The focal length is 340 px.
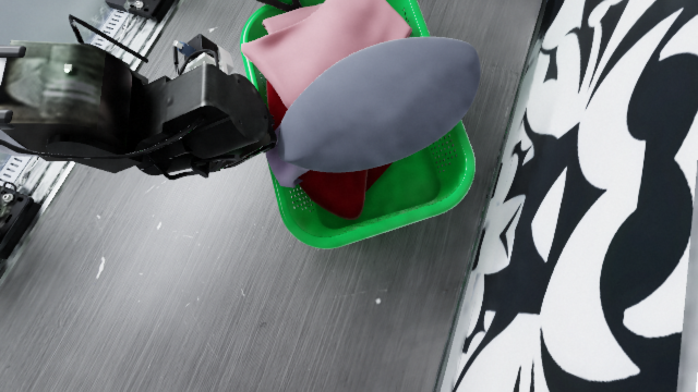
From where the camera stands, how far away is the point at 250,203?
584mm

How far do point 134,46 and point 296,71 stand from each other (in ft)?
1.624

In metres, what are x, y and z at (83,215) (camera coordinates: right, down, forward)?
(-0.465, 0.033, 0.599)

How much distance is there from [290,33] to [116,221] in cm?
44.0

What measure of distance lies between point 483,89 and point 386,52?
30.8 centimetres

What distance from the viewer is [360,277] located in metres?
0.535

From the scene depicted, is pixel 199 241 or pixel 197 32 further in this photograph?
pixel 197 32

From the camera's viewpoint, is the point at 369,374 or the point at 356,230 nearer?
the point at 356,230

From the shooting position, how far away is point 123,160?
0.271 meters

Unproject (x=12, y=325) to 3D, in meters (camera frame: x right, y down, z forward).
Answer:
(-0.540, 0.207, 0.549)

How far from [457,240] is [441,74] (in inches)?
10.58

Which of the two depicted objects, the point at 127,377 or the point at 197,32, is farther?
the point at 197,32

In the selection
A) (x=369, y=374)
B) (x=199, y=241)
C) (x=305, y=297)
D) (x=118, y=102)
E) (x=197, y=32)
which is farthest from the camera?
(x=197, y=32)

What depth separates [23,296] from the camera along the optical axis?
0.562 m

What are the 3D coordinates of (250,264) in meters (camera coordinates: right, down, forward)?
(-0.159, 0.110, 0.552)

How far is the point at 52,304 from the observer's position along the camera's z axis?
21.82 inches

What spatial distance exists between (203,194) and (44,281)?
29.2 cm

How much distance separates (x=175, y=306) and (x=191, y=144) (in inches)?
14.22

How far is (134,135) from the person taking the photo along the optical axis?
0.280 metres

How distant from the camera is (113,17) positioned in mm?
732

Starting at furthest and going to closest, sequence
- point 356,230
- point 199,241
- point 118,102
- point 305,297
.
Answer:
point 199,241 → point 305,297 → point 356,230 → point 118,102

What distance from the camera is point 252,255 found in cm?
55.6

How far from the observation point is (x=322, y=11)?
45.0 centimetres
